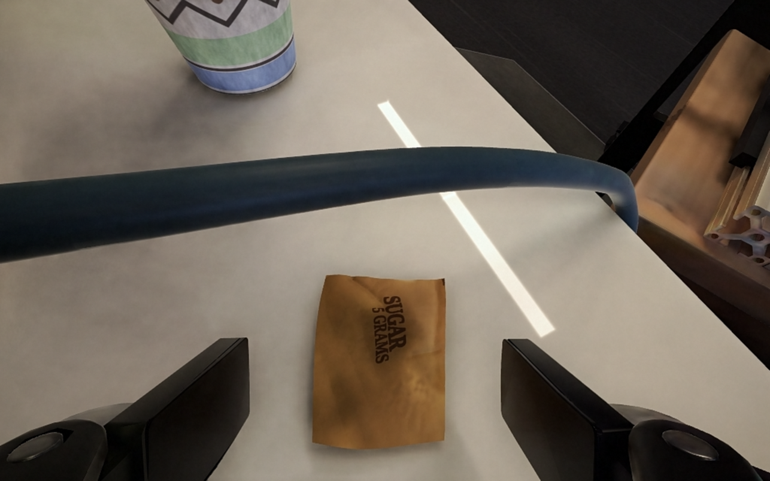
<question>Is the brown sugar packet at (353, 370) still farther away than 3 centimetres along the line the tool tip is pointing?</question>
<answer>no</answer>
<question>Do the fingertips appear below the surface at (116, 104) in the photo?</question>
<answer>yes</answer>
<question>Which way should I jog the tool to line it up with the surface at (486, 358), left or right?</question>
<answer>right</answer>
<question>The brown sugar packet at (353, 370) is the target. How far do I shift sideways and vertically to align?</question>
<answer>left 0.8 centimetres and down 1.0 centimetres</answer>
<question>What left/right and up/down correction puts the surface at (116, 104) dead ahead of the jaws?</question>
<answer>left 14.4 centimetres and up 10.1 centimetres</answer>
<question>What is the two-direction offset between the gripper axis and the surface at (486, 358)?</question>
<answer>right 3.9 centimetres and down 1.0 centimetres</answer>
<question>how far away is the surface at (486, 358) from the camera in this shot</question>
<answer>approx. 11.7 centimetres</answer>
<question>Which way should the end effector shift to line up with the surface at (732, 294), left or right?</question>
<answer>right</answer>
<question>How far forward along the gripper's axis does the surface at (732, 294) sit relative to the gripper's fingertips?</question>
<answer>approx. 13.8 centimetres</answer>
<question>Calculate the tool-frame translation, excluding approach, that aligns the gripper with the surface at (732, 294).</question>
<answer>right 25.3 centimetres and down 1.7 centimetres</answer>
